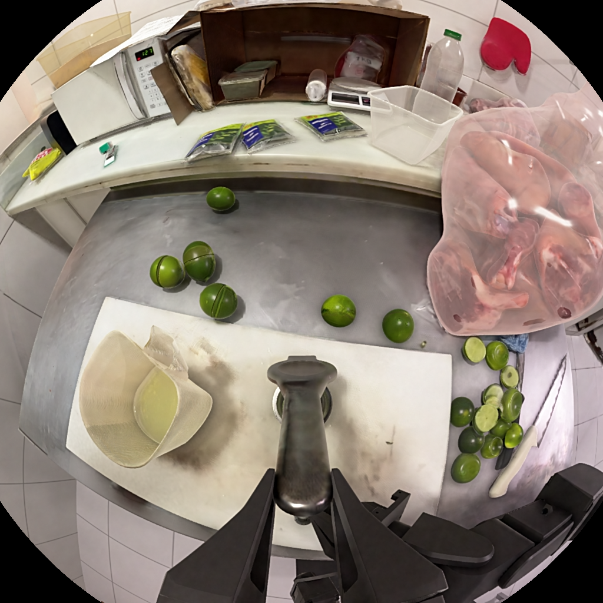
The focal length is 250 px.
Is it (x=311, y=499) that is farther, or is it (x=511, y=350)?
(x=511, y=350)

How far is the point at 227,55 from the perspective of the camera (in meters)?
0.441

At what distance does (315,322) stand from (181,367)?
190 mm

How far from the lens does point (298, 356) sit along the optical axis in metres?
0.274

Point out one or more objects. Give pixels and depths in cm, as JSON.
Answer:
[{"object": "green lime", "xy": [461, 410], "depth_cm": 27.0}, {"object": "empty clear plastic container", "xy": [408, 127], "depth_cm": 31.4}, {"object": "cream container", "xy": [125, 423], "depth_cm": 23.5}, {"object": "silver metal citrus squeezer", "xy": [304, 391], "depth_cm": 18.0}]

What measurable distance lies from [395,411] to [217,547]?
288mm

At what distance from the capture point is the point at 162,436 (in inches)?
9.87

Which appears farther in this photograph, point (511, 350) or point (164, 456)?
point (511, 350)

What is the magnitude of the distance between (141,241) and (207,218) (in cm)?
14.9

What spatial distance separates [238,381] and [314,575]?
0.240m

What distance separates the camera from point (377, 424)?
277 mm

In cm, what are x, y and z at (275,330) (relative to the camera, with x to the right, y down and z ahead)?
(-3.6, 4.0, 34.3)

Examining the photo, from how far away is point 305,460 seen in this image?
0.346ft

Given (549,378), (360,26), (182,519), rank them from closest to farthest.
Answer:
(182,519)
(549,378)
(360,26)

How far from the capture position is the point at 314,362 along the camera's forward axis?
10.07 inches

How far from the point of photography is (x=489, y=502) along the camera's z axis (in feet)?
0.704

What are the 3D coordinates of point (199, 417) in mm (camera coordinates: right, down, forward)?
(-115, 131, 243)

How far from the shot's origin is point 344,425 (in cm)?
27.8
